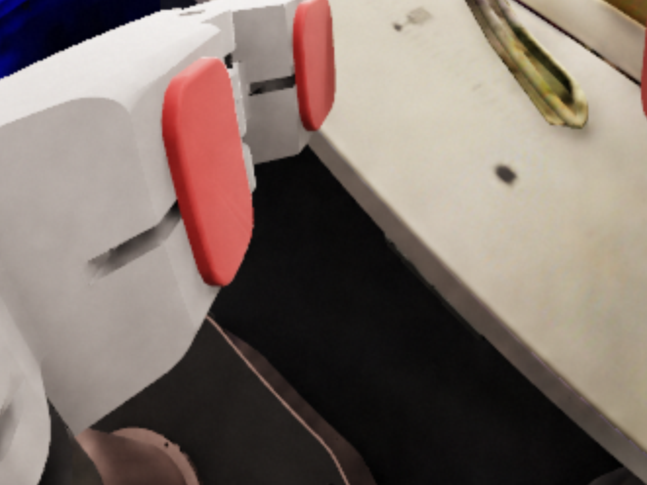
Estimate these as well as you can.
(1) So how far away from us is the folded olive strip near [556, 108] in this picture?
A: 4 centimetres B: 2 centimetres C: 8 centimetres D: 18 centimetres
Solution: D
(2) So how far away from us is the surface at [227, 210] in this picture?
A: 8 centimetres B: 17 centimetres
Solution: A
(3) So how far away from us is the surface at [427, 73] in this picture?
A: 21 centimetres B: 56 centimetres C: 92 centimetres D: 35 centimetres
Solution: A
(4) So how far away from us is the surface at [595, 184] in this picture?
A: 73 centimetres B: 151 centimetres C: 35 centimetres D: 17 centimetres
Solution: D
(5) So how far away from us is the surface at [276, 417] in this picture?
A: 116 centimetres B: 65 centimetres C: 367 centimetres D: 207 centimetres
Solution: B
